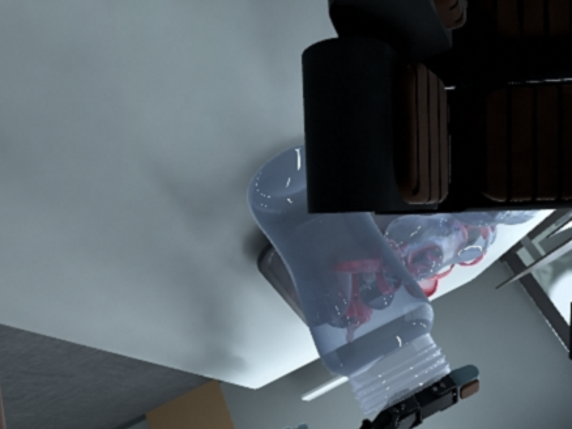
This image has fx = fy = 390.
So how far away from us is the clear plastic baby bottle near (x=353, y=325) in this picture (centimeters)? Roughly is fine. Around 18 cm.
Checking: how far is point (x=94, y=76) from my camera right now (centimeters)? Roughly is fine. Around 15 cm.
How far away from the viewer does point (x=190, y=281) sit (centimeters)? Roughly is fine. Around 33 cm.
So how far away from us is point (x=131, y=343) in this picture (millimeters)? Around 390 mm.
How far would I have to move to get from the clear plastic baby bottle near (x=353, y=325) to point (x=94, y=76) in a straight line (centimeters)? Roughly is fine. Around 14 cm.
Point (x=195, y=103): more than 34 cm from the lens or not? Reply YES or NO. NO.
